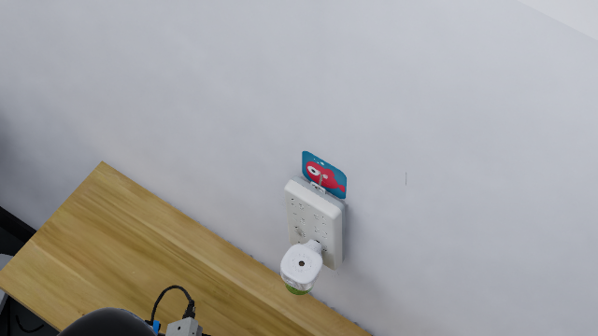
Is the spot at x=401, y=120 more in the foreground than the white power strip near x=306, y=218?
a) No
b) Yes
b
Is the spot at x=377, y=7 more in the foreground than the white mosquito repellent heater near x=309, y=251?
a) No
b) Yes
b
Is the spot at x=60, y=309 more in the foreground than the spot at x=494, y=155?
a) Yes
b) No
b
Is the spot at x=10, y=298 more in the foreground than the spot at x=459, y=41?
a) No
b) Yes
a
